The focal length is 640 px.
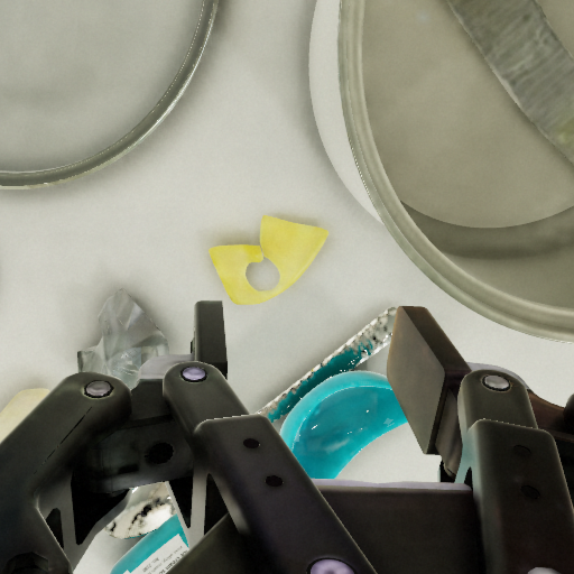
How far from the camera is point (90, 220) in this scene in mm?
274

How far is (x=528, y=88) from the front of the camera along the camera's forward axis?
0.28m

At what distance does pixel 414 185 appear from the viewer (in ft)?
0.93

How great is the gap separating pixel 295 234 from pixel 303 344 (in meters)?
0.05

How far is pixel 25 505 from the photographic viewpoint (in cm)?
8.3

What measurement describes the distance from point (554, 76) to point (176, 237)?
163 millimetres

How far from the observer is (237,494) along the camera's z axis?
3.38 inches

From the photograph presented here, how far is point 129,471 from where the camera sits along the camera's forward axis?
0.12 metres

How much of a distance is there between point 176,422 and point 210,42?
19.3 centimetres

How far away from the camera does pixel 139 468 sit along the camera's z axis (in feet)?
0.39

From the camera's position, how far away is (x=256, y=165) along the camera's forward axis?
27.8cm

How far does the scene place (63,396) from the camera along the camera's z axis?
0.11m

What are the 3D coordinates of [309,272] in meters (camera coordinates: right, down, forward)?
(0.009, -0.005, 0.293)

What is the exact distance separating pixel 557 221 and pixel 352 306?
0.299ft

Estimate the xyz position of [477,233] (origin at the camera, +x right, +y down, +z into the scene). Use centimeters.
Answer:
(7.9, -2.1, 29.3)

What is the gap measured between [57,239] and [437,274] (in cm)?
16.5

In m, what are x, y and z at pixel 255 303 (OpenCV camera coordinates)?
(-0.016, 0.008, 0.291)
